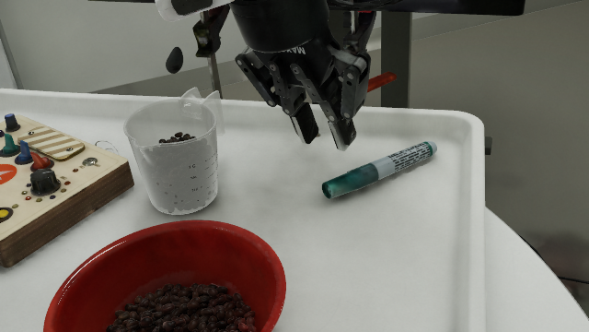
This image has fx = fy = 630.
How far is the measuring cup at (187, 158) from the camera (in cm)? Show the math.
Actual size ≈ 11.0 cm
Opposite edges: (166, 99), (205, 206)
Apparent size = √((205 − 166)² + (206 − 99)²) = 114 px
Distance = focal length × actual size / apparent size = 630 × 11.0 / 114 = 60.8 cm
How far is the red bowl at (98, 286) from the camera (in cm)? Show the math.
Actual size ≈ 15.7 cm
Opposite edges: (69, 275), (285, 275)
Apparent size = 285 − 69 = 216 px
Distance = focal length × actual size / apparent size = 630 × 15.7 / 216 = 45.8 cm
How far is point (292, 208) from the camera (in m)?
0.595
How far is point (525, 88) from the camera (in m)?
2.313
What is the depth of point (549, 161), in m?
1.913
